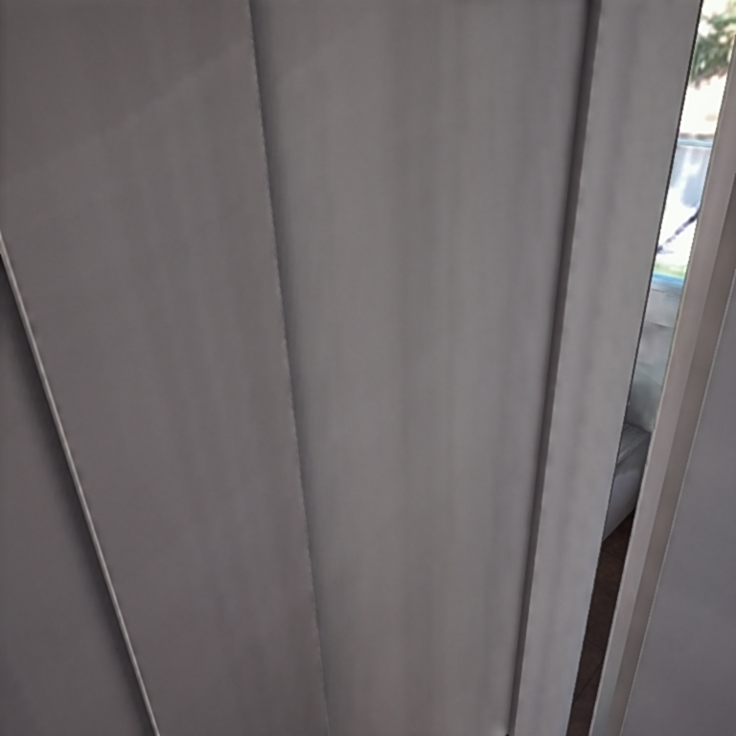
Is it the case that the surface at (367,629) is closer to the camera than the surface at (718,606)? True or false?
true
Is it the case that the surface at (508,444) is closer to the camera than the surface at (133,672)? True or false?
false
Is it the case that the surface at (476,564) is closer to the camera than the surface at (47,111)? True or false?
false
